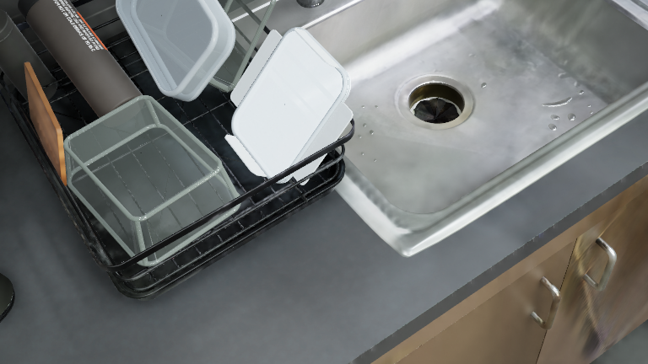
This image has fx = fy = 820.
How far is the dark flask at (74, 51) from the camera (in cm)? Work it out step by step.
Real size ≈ 5.6 cm
Edges: (58, 64), (96, 35)
Size in the image = √((96 - 58)² + (64 - 35)²) = 48 px
Distance = focal length × real size / size in the image = 820 × 5.6 / 48 = 95.7 cm
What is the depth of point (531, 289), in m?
1.129
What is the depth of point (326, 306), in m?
0.890
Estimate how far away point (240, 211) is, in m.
0.922
